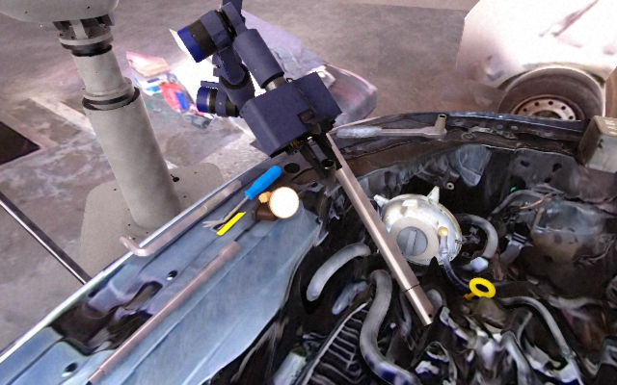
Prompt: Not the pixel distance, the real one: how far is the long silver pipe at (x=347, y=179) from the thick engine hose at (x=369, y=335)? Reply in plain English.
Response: Looks like 300mm.

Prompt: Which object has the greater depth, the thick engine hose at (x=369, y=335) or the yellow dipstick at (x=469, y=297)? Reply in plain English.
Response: The yellow dipstick is more distant.

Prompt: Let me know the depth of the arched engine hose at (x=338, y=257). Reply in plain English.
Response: It's about 645mm away.

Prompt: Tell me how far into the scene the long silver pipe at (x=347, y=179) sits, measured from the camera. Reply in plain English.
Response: Around 699mm.

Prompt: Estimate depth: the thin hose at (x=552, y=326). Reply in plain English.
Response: Maybe 531mm.

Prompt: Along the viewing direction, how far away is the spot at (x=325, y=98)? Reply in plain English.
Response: Depth: 570mm.

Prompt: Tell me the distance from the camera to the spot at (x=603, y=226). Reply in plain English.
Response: About 703mm.

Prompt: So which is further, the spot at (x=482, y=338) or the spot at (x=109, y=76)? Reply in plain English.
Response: The spot at (x=109, y=76) lies farther out.

